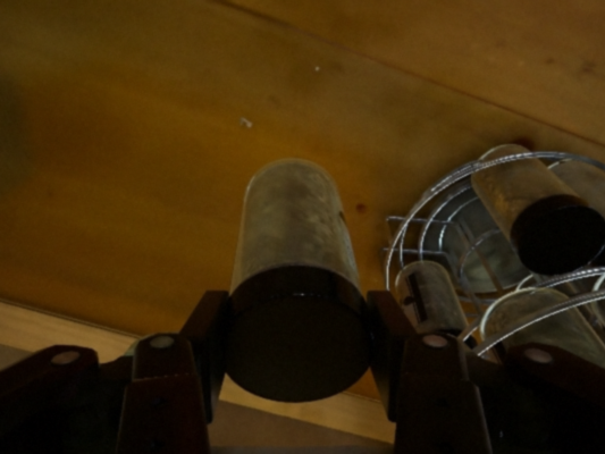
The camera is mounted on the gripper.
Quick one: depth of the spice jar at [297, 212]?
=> 14.8 cm
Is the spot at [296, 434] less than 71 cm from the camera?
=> yes
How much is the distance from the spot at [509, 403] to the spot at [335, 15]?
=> 25.6 cm
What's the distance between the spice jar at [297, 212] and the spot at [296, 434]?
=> 32.1 cm
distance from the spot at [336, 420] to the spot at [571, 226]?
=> 29.3 cm
